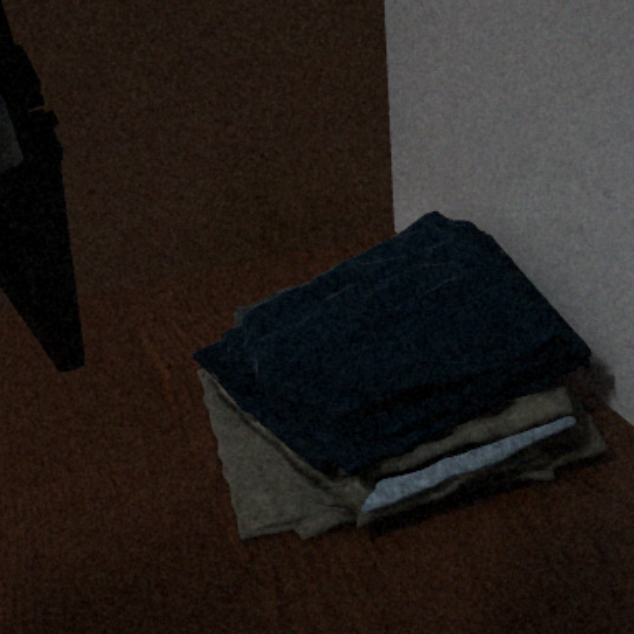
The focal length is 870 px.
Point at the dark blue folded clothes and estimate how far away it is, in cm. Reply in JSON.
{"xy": [311, 355], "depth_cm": 73.7}
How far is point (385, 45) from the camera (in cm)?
104.3
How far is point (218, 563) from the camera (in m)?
0.643
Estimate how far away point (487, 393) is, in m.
0.710
